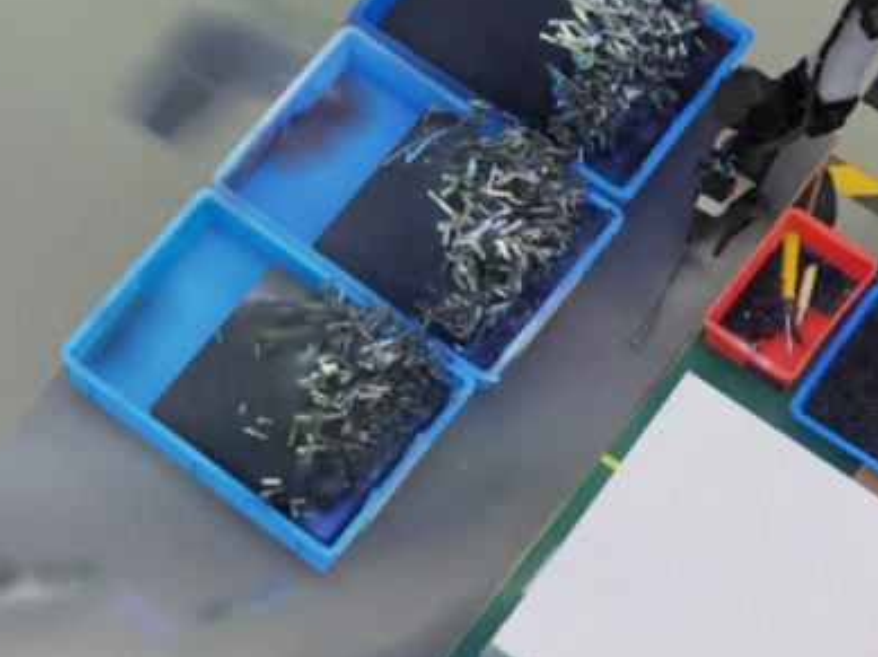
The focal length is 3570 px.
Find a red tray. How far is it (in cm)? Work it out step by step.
Location: (829, 242)
Edges: (737, 363), (836, 232)
Apparent span = √((836 - 737)² + (363 - 232)²) = 164 px
Real span ≈ 20.1 cm
Depth = focal length × real span / apparent span = 3570 × 20.1 / 164 = 437.5 cm
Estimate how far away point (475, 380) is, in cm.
435.7
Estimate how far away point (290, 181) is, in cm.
449.2
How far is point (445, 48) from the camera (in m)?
4.482
